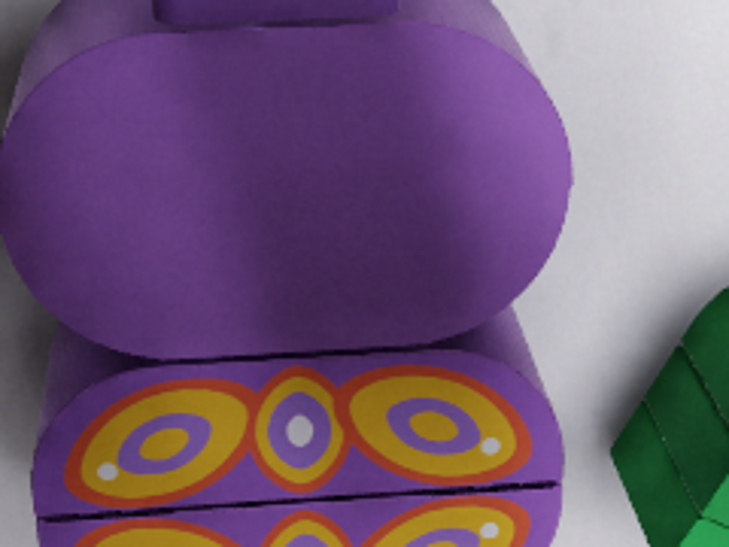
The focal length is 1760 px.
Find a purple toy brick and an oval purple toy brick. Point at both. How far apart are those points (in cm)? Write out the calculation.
Purple toy brick: at (463, 433), depth ≈ 21.1 cm
Oval purple toy brick: at (359, 192), depth ≈ 19.5 cm
Offset across the image ≈ 2.9 cm
Depth offset = 21.1 - 19.5 = 1.6 cm
Distance = √(offset across the image² + depth offset²) = √(2.9² + 1.6²) = 3.3 cm
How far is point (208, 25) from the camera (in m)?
0.186
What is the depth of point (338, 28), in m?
0.186
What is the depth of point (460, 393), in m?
0.208
